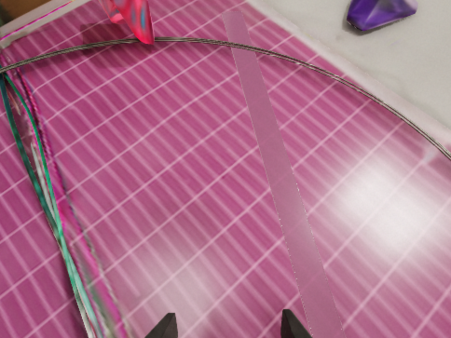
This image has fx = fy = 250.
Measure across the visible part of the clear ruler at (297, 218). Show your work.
Real size ~ 1.9 cm
Opposite edges: (280, 224), (307, 216)
Size in the image = sqrt((307 - 280)**2 + (224 - 216)**2) = 28 px
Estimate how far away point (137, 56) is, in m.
0.215
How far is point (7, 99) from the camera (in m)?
0.195
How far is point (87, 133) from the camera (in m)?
0.189
